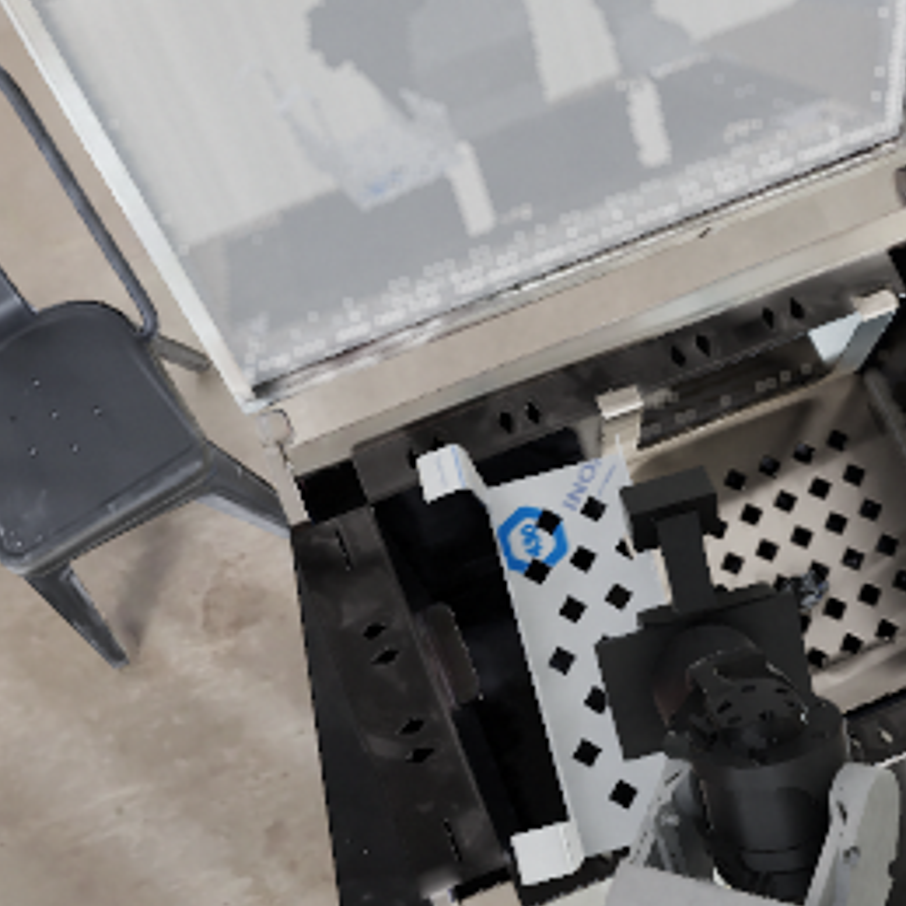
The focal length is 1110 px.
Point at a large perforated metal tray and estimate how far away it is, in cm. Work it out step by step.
Pixel: (774, 421)
Endpoints: (759, 402), (875, 698)
Size in pixels = √((875 − 759)² + (698 − 402)²) = 318 px
Physical size ≈ 24.1 cm
Distance = focal length × physical size ÷ size in pixels = 1110 × 24.1 ÷ 318 = 84.1 cm
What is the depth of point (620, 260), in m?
0.759
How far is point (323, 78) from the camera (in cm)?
61.2
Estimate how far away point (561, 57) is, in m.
0.650
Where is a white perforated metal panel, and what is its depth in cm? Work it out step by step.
Pixel: (617, 827)
Endpoints: (528, 479), (620, 845)
Size in pixels = √((620 − 528)² + (845 − 479)²) = 377 px
Physical size ≈ 22.9 cm
Distance = focal length × physical size ÷ size in pixels = 1110 × 22.9 ÷ 377 = 67.4 cm
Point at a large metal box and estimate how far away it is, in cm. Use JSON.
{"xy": [526, 1], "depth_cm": 61.6}
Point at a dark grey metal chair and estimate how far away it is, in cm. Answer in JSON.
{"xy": [113, 439], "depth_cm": 148.2}
